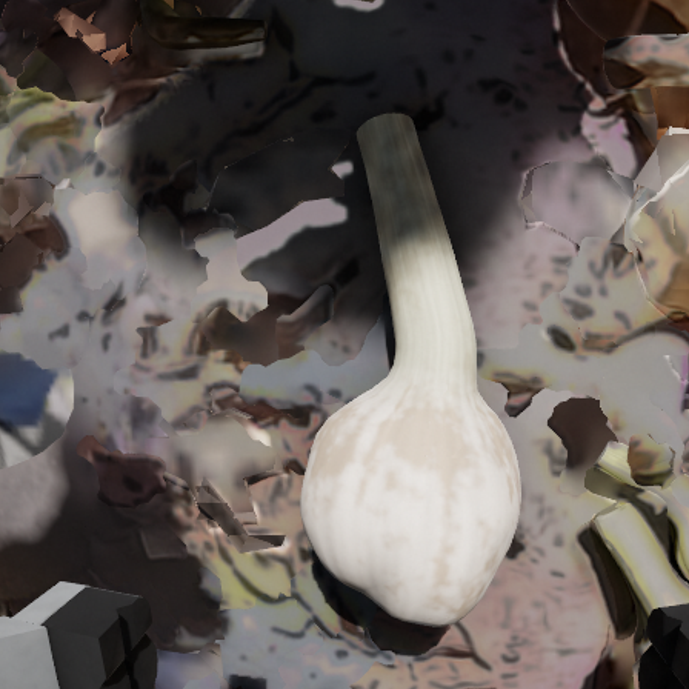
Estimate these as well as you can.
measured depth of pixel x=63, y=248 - 21.5 centimetres
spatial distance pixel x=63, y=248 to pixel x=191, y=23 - 9.9 centimetres
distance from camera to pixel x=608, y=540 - 19.0 centimetres
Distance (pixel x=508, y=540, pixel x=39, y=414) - 18.2 centimetres
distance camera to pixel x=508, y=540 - 15.4 centimetres
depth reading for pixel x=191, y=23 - 20.2 centimetres
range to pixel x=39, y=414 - 22.0 centimetres
